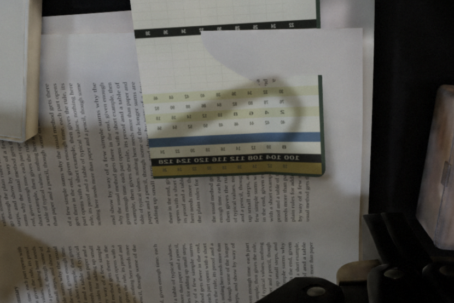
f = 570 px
[INFO] fingers closest to the point at x=441, y=75 or the small rectangular box at x=449, y=212: the small rectangular box at x=449, y=212
[INFO] the striped printed card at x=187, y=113 along-axis distance ahead of gripper: 14.8 cm
[INFO] wrist-cam end effector alignment to the striped printed card: left 7.7 cm, up 1.0 cm
